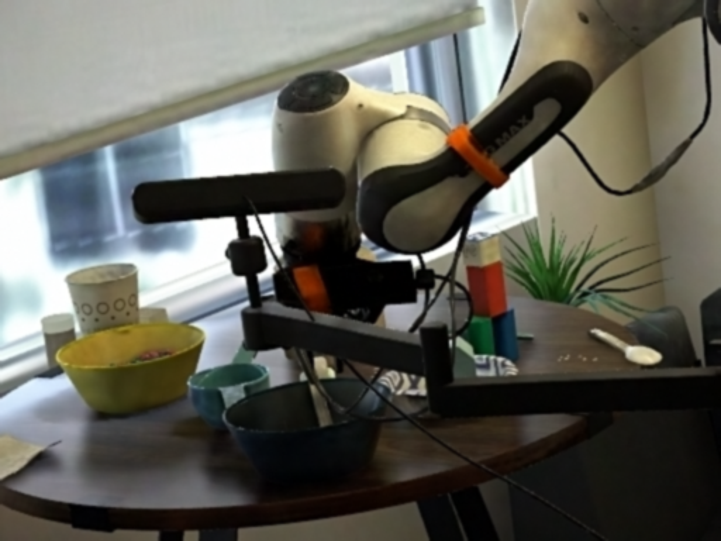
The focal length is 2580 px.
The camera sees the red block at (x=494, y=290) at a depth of 2.91 metres.
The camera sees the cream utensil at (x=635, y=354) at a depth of 2.88 metres.
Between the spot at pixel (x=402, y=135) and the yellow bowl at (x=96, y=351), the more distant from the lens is the yellow bowl at (x=96, y=351).
